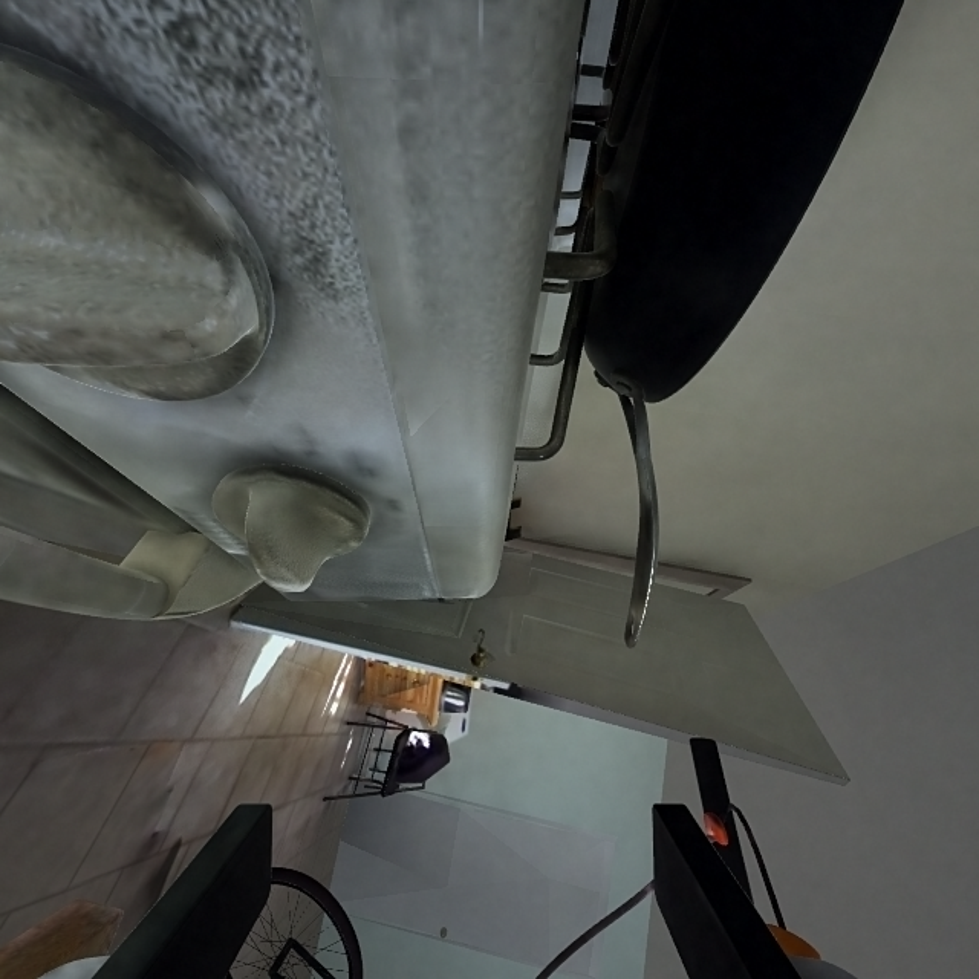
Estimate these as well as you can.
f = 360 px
**Question:** For alignment with the burner knob at pixel (277, 511), how should the TCP move across and up or down in its own frame?
[A] right 2.4 inches, up 2.9 inches
[B] right 2.4 inches, down 2.9 inches
[C] left 2.4 inches, up 2.9 inches
[D] left 2.4 inches, down 2.9 inches
**Answer:** C

**Question:** The burner grate at pixel (591, 262) is the target. How far do I shift sideways and vertically to align?
[A] left 1.5 inches, down 6.1 inches
[B] right 1.5 inches, down 6.1 inches
[C] right 1.5 inches, up 6.1 inches
[D] left 1.5 inches, up 6.1 inches
**Answer:** C

**Question:** what sideways move puts the gripper in line with the surface at (692, 367)?
[A] right 3.5 inches
[B] left 3.5 inches
**Answer:** A

**Question:** What's the planar correction from the current tool axis to the surface at (329, 481)?
[A] left 1.9 inches, up 3.3 inches
[B] right 1.9 inches, down 3.3 inches
[C] left 1.9 inches, down 3.3 inches
[D] right 1.9 inches, up 3.3 inches
**Answer:** A

**Question:** how far is the hand from the surface at (712, 753) at the finger tips
[A] 10.3 inches
[B] 16.3 inches
**Answer:** B

**Question:** The burner grate at pixel (591, 262) — how far ahead of the fingertips along the approach axis (inches)?
**Answer:** 0.7 inches

**Question:** What forward distance along the gripper's axis separates the fingertips from the burner knob at pixel (277, 511) (inches)?
**Answer:** 0.6 inches

**Question:** how far in front of the tool tip is the surface at (329, 481), along the approach
[A] 2.2 inches
[B] 1.0 inches
[C] 0.5 inches
**Answer:** B

